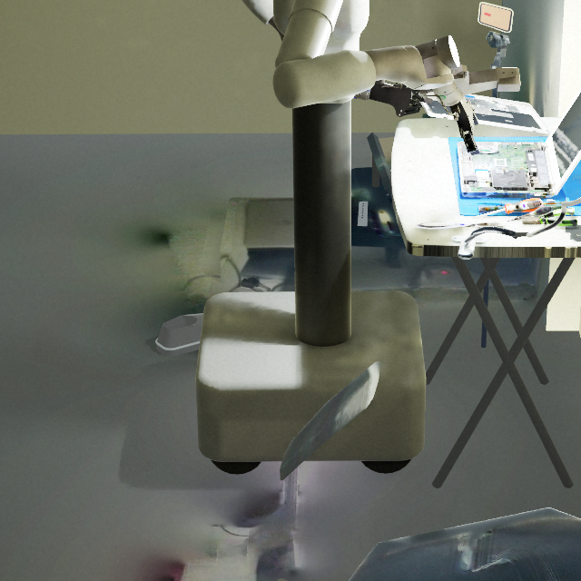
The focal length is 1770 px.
The 3D distance between the white keyboard top case at pixel (483, 105) and the surface at (254, 413) comes to 93 cm.
The 3D distance between the surface at (235, 408) and the surface at (285, 36) comes to 95 cm.
The 3D distance between the surface at (260, 359) and the surface at (349, 10) comes to 84 cm.
The 3D distance between the surface at (372, 354) and the surface at (358, 297) comes to 30 cm.
Between the white keyboard top case at pixel (483, 105) and the surface at (285, 36), the one closer to the camera is the surface at (285, 36).
The z-distance from the camera to the surface at (372, 354) is 404 cm.
From the viewpoint of this photo, the surface at (260, 359) is 403 cm away.
The surface at (235, 408) lies at roughly 396 cm from the camera.
